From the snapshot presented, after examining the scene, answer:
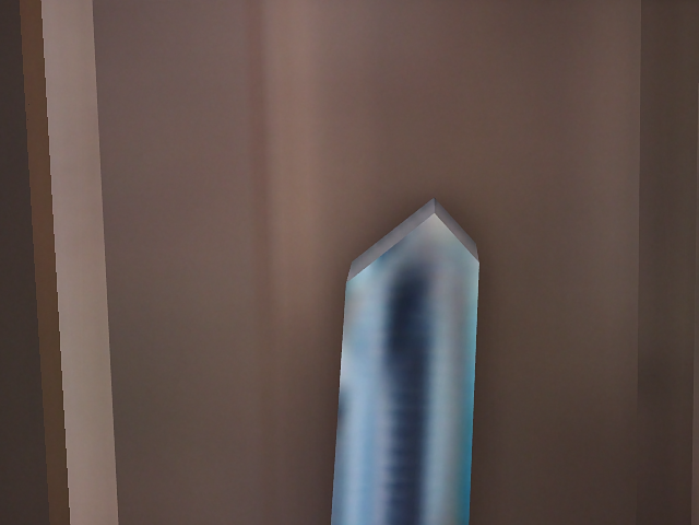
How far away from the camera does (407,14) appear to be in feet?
0.573

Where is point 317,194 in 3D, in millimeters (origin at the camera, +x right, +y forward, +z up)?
(-7, 178, 15)

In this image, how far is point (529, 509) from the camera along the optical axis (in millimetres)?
185

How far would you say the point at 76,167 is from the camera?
173 millimetres

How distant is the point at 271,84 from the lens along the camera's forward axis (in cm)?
17.6

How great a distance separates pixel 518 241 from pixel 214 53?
0.078 meters

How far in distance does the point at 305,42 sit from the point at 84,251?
0.215 ft

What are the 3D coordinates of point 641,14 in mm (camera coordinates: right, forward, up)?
(63, 175, 53)

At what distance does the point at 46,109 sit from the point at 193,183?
0.033 meters

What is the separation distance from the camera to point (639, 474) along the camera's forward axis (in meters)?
0.184

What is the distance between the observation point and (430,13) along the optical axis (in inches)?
6.88

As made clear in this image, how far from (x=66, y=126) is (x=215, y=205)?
3.5 cm

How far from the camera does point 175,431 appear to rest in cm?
18.2

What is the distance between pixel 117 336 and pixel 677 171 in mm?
127

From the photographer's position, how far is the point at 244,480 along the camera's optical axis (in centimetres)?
18.4

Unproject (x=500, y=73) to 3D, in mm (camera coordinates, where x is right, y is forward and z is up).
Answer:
(33, 176, 41)

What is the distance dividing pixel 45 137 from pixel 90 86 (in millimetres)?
15

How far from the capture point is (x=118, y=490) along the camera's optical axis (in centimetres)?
18.4
